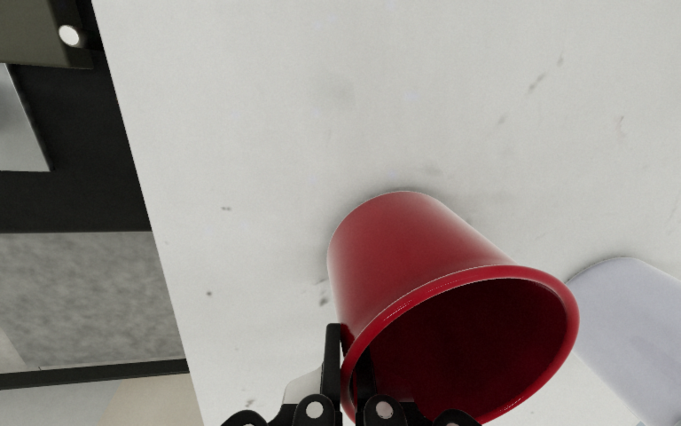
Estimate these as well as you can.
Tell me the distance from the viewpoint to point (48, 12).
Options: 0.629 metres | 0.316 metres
0.316 metres
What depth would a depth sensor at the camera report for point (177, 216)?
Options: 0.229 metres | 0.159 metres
0.159 metres
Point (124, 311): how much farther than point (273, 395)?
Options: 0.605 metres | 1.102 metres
0.605 metres
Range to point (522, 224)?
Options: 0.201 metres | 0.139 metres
0.201 metres
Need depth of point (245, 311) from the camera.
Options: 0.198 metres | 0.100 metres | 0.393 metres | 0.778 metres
0.198 metres
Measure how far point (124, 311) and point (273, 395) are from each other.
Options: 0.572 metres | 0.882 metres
0.882 metres
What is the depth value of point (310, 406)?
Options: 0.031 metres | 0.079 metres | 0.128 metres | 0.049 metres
0.079 metres
